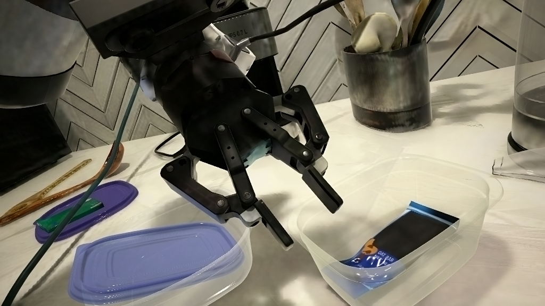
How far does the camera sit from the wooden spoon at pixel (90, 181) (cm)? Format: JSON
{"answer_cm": 71.1}

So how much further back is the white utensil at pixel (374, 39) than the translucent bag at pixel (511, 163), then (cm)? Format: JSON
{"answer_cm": 18.8}

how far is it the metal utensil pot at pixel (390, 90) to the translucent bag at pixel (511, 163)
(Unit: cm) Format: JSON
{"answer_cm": 20.6}

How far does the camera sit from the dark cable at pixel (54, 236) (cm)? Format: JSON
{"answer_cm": 42.4}

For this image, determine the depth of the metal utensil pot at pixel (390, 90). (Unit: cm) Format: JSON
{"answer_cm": 49.8}

